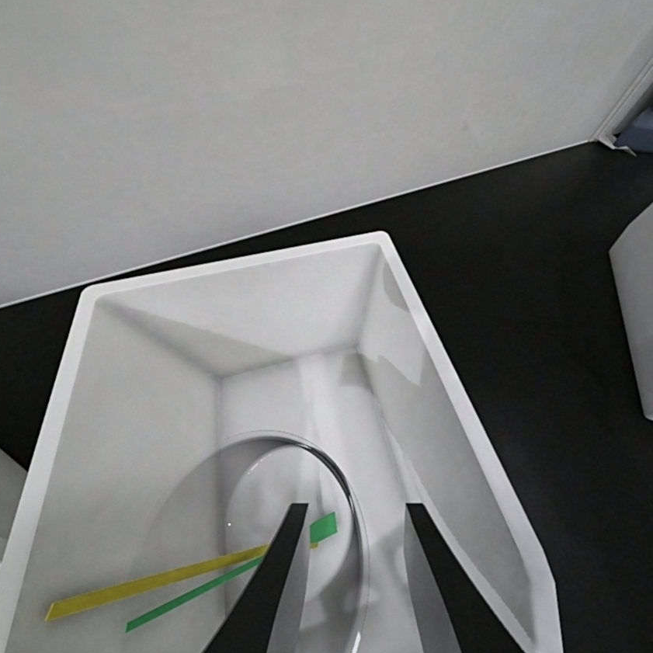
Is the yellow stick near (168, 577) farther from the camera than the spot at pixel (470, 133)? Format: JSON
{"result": false}
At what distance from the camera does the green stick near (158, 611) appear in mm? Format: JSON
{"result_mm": 106}
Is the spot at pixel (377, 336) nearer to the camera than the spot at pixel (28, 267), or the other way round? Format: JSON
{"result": "spot at pixel (377, 336)"}
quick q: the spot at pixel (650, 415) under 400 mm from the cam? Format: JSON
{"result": true}
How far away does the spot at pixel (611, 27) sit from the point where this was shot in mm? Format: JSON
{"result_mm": 228}
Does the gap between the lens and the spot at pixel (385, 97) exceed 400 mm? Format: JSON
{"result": false}
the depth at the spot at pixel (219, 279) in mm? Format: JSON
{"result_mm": 141}
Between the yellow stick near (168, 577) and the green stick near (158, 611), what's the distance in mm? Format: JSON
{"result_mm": 8}
